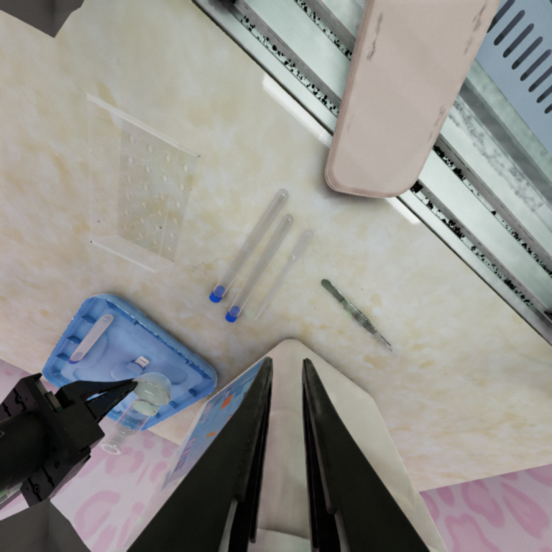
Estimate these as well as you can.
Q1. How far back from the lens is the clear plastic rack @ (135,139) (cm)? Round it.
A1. ~14 centimetres.

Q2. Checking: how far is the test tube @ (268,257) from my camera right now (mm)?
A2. ~183 millimetres.

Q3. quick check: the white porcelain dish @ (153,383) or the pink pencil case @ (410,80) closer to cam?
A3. The pink pencil case.

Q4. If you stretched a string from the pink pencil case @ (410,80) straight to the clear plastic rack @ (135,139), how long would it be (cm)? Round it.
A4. ~20 centimetres.

